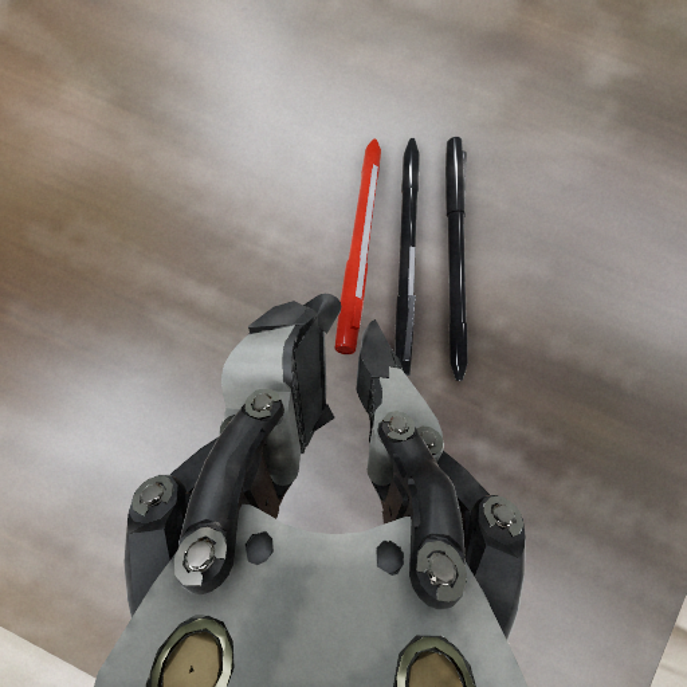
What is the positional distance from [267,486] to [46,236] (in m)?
0.235

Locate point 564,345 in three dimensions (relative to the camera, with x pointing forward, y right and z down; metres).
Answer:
(0.187, 0.133, 0.001)

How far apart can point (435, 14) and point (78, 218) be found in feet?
0.875

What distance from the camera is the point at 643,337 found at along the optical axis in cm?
18.5

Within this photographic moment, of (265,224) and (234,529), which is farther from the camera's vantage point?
(265,224)

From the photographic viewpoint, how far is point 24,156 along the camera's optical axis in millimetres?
205

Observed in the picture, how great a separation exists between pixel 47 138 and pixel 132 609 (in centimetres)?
28.2

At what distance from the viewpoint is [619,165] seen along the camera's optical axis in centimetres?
19.2

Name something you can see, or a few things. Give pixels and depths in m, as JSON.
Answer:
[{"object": "red pen", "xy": [368, 195], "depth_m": 0.167}, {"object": "black pen", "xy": [409, 184], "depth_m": 0.184}]

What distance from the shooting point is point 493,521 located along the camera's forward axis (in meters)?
0.073

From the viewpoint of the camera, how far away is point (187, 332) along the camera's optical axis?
194 mm

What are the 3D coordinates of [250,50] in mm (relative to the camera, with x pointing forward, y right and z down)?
(204, -61, -193)

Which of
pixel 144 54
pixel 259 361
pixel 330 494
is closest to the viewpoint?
pixel 259 361

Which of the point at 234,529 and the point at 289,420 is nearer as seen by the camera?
the point at 234,529

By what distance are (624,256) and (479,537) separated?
20.7 cm

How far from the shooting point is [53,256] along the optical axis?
20.0 cm

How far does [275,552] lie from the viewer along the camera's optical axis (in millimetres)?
61

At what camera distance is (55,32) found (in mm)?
209
